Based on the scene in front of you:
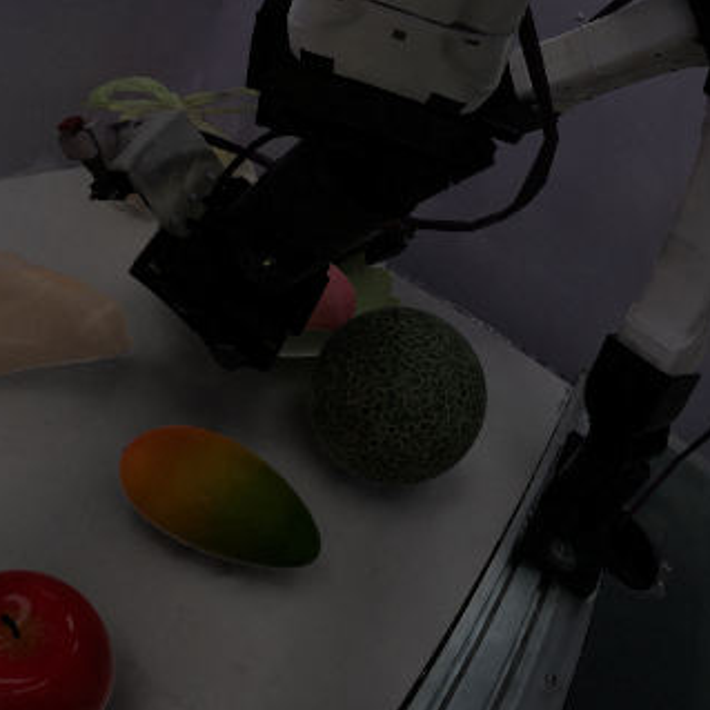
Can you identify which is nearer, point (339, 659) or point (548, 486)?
point (339, 659)

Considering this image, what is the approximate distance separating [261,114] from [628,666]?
1.350 ft

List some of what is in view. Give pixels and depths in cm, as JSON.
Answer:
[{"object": "dark green round fruit", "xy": [403, 395], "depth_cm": 33.8}, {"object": "red fake fruit", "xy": [25, 684], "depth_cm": 15.0}, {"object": "oval fake produce", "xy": [192, 492], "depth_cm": 27.1}]

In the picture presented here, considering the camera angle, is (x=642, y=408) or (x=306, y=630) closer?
(x=306, y=630)

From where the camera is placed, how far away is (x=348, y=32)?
0.130 meters

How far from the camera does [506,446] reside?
0.504 metres

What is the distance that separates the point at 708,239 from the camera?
33.4 cm

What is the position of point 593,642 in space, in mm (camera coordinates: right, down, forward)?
(174, 197, 343)

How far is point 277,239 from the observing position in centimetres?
26.3

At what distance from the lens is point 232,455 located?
29.3 cm

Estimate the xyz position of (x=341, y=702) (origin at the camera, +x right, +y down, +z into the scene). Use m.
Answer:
(-0.004, 0.178, 0.254)

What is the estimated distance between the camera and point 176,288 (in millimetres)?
301

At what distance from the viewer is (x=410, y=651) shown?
11.62 inches

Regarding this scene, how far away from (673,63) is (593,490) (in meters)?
0.344

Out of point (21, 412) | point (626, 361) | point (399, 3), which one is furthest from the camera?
point (626, 361)

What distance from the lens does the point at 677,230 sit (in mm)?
353

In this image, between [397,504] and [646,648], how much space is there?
0.229m
